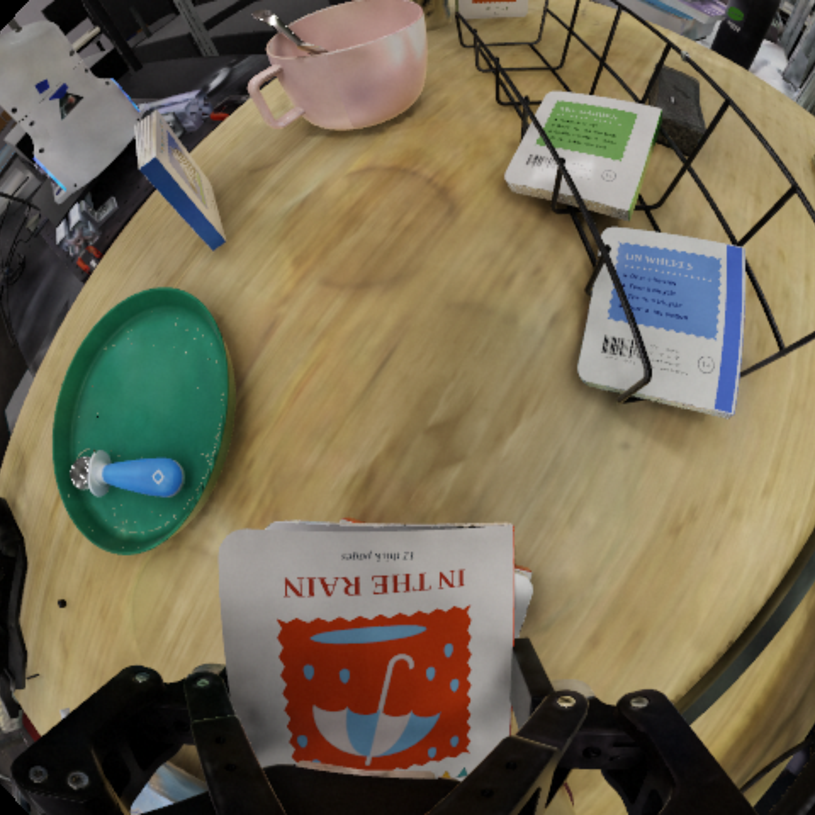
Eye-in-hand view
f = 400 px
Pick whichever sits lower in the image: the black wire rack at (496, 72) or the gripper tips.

The gripper tips

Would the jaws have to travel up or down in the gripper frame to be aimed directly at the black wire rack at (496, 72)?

Up

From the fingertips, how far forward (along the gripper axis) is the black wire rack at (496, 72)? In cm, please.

7.9 centimetres

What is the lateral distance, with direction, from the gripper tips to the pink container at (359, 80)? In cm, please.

3.8 centimetres left

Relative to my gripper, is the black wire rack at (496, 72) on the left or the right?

Right

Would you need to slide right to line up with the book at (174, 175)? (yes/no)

No

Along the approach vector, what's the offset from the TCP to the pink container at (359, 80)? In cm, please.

6.0 centimetres

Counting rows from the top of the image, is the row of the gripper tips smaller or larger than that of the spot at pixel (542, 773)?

Smaller

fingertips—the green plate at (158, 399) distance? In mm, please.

218 millimetres

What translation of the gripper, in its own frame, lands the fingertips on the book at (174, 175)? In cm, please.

15.1 centimetres left, then 24.2 centimetres up, then 3.9 centimetres forward

